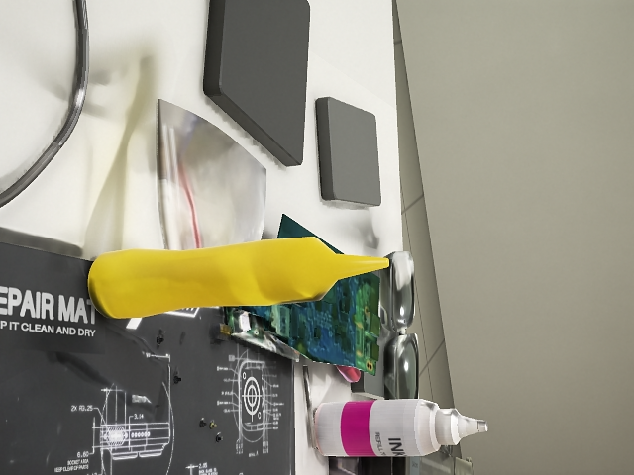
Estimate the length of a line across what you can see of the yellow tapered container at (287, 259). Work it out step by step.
Real size: about 2.9 cm
Edges: (236, 243), (240, 305)
Size in pixels = sqrt((240 - 236)^2 + (305 - 243)^2) = 62 px
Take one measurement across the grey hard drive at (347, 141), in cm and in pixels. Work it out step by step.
Real size: about 8.2 cm
Edges: (345, 103), (351, 204)
Size in pixels = sqrt((351 - 345)^2 + (204 - 103)^2) = 101 px
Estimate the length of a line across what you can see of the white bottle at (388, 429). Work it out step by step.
Real size: about 4.0 cm
Edges: (388, 399), (388, 456)
Size in pixels = 456 - 399 = 57 px
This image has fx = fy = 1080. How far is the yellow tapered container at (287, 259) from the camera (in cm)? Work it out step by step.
Depth = focal length * real size / size in pixels = 1080 * 2.9 / 62 = 50.5 cm
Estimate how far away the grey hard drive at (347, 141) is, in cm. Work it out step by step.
Depth = focal length * real size / size in pixels = 1080 * 8.2 / 101 = 87.7 cm
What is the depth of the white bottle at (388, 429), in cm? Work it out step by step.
Depth = focal length * real size / size in pixels = 1080 * 4.0 / 57 = 75.8 cm
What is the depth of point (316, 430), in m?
0.778
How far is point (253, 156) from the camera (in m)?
0.714
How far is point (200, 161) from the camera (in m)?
0.631
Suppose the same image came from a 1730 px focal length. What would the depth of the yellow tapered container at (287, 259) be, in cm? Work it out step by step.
Depth = focal length * real size / size in pixels = 1730 * 2.9 / 62 = 80.9 cm
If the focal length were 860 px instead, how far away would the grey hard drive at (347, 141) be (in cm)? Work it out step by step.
Depth = focal length * real size / size in pixels = 860 * 8.2 / 101 = 69.8 cm
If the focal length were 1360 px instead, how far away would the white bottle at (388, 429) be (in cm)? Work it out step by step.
Depth = focal length * real size / size in pixels = 1360 * 4.0 / 57 = 95.4 cm
